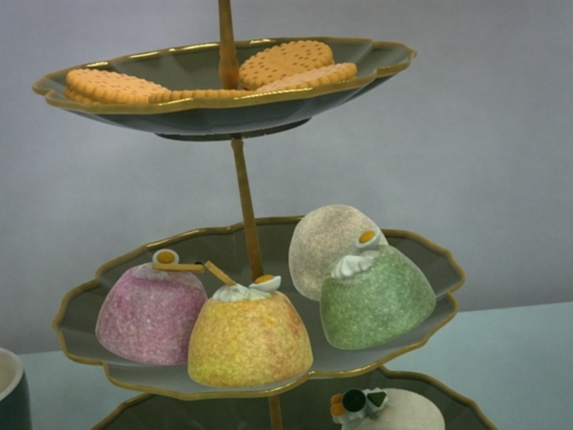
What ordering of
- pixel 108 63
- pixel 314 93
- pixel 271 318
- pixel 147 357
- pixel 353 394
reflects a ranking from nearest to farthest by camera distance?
pixel 314 93 → pixel 271 318 → pixel 147 357 → pixel 108 63 → pixel 353 394

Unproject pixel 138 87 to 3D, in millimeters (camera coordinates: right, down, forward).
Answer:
(-67, -58, 391)

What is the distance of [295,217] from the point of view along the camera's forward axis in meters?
0.523

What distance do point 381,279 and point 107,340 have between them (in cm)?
13.0

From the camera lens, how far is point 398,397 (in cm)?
48.2

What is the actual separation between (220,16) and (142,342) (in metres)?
0.152

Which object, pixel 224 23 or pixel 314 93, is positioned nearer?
pixel 314 93

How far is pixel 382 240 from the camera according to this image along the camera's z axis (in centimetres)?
46.1

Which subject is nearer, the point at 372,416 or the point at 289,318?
the point at 289,318

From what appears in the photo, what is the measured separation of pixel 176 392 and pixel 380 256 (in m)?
0.115

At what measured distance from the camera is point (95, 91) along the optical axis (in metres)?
0.369

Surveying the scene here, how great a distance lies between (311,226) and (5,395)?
0.571 feet

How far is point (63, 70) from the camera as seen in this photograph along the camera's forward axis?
1.373ft

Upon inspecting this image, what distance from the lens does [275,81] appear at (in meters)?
0.411

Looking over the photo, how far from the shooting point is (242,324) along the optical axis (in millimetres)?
363

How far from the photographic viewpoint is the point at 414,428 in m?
0.465

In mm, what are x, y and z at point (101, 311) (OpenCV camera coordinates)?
(-88, 46, 409)
